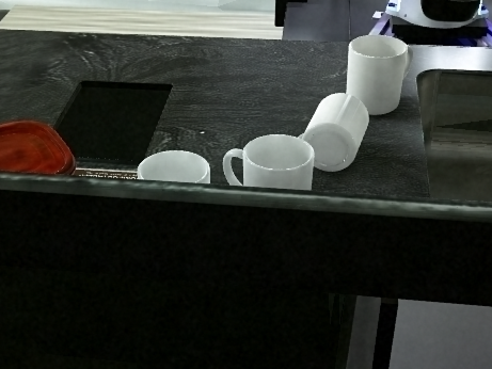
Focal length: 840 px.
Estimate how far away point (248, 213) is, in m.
0.826
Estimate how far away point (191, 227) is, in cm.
84.8
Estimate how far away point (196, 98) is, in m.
1.230
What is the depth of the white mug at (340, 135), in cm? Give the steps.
Physical span ≈ 6.9 cm
Edges: (312, 117), (358, 147)
Apparent span = √((358 − 312)² + (147 − 117)²) = 55 px
Depth = focal length × physical span ÷ apparent span = 840 × 6.9 ÷ 55 = 105.4 cm
